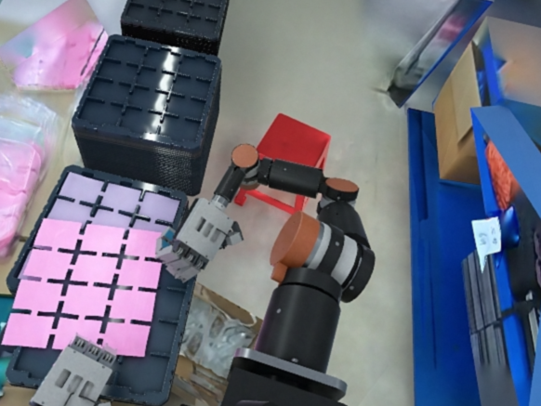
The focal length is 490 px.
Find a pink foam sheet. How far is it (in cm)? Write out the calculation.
Position in the image: (134, 275)
Edge pixels: (20, 281), (155, 297)
Size in the image = sqrt((155 - 20)^2 + (297 - 281)^2) = 136 px
True size ≈ 31.0 cm
Distance = focal length * true size / size in the image = 490 * 31.0 / 136 = 111.7 cm
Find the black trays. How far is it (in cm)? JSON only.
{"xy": [153, 176], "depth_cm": 144.8}
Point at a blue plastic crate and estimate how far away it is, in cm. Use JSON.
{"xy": [524, 254], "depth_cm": 155.5}
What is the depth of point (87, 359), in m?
0.950
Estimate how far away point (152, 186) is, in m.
1.363
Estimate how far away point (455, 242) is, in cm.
247.7
